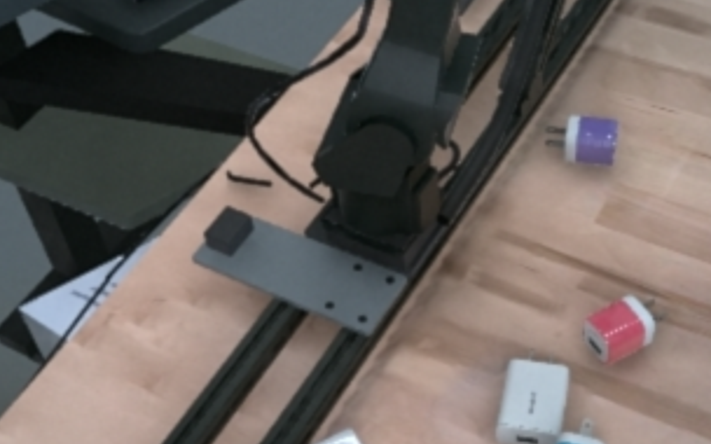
Operator: Is the camera more than 170 centimeters away from the white charger cube at column 536, row 410?
Robot: No.
Operator: what is distance between the white charger cube at column 536, row 410 and the point at column 550, row 85
[cm]
Robot: 30.8 centimeters.
Operator: Can you tell me whether the point at column 78, row 66 or the point at column 356, row 248 is closer to the camera?
Robot: The point at column 356, row 248.
